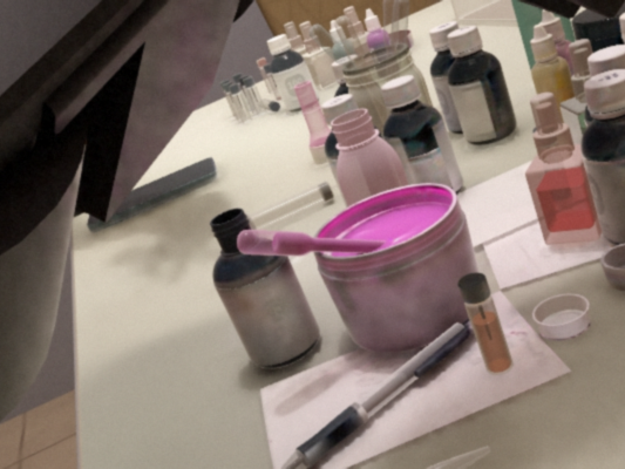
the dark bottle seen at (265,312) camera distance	498 millimeters
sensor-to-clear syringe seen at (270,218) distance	739 millimeters
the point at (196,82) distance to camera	268 millimeters
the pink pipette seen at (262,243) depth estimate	461 millimeters
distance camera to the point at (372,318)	472 millimeters
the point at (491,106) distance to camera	718 millimeters
